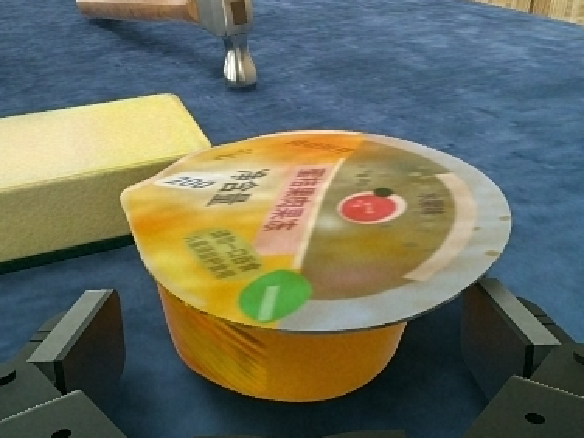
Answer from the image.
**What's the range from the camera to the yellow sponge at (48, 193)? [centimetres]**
18.8cm

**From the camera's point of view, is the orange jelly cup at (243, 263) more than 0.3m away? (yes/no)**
No

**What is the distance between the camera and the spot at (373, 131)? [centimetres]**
29.3cm

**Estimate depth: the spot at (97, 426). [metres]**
0.077m

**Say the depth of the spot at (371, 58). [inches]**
16.1in

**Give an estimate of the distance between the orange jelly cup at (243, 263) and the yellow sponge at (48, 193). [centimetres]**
9.1cm

